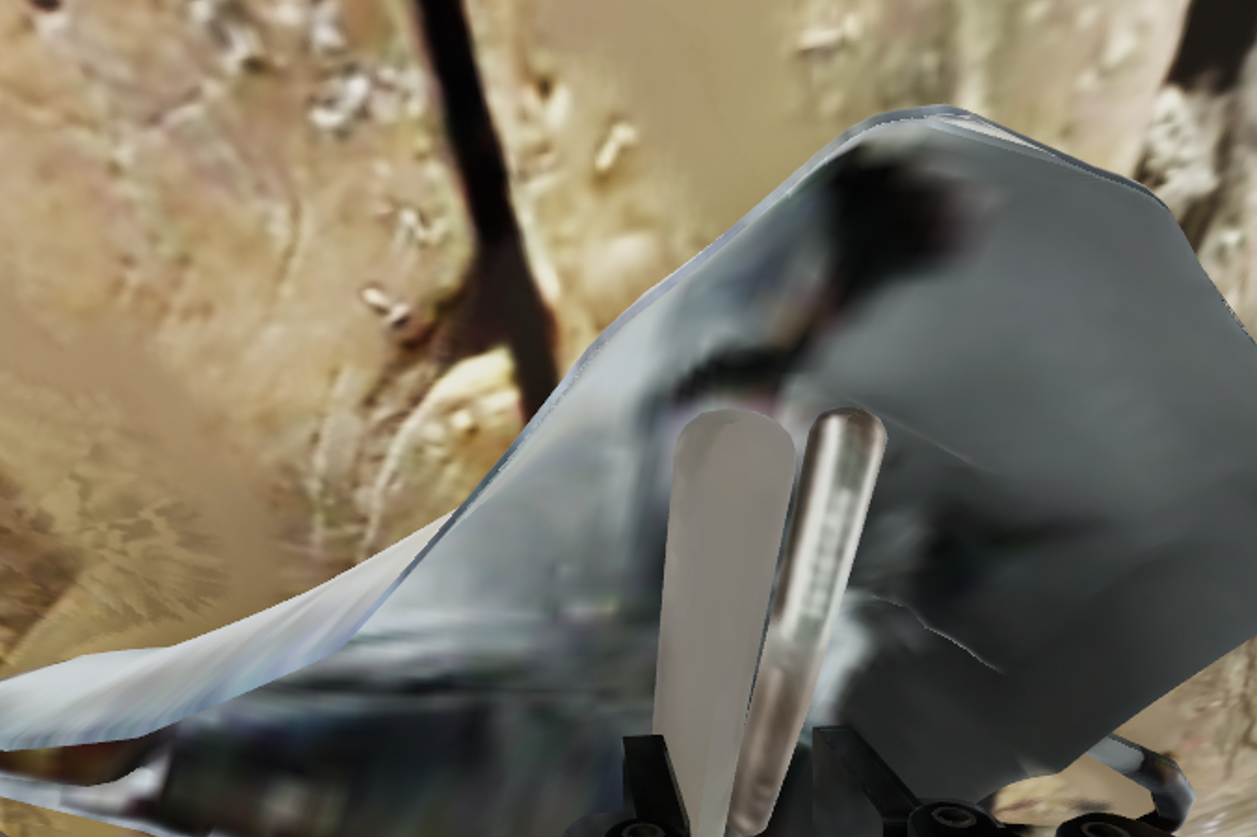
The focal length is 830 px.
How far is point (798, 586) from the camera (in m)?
0.151
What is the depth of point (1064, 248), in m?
0.103
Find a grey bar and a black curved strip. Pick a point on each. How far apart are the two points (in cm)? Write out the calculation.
Grey bar: at (707, 625), depth ≈ 14.8 cm
Black curved strip: at (1170, 778), depth ≈ 24.0 cm
Offset in the image plane ≈ 15.8 cm
Depth offset = 24.0 - 14.8 = 9.2 cm
Total distance = √(offset in the image plane² + depth offset²) = √(15.8² + 9.2²) = 18.3 cm
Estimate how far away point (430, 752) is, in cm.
20.1
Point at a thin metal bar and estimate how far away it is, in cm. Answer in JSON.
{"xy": [807, 575], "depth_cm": 14.8}
